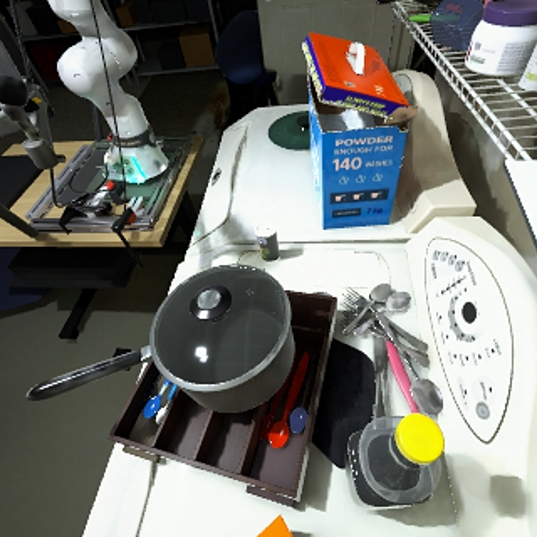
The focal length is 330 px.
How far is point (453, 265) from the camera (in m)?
0.570
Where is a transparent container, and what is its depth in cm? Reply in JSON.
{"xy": [383, 458], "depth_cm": 32.1}
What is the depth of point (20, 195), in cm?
121.1
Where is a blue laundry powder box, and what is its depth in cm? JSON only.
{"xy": [356, 182], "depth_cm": 68.2}
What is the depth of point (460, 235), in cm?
57.8
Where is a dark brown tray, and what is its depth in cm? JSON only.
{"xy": [262, 469], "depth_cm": 46.3}
